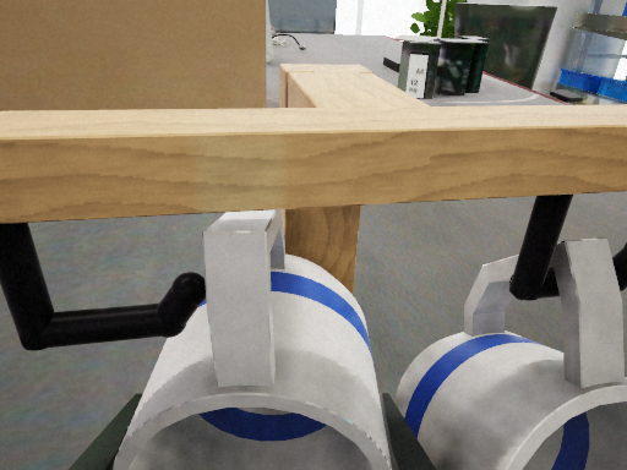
Input: Estimate the camera's range to the wooden rack at x=194, y=154. Answer in centimetres.
Output: Depth: 6.2 centimeters.
Input: When you look at this photo, can you tell me which of the two, pixel x=430, y=302 or pixel x=365, y=257, is positioned farther away from the camera that took it?
Output: Looks like pixel x=365, y=257.
Input: I want to know how far pixel x=521, y=162 is from the camera. Answer in centimetres.
Output: Roughly 7.3 centimeters.
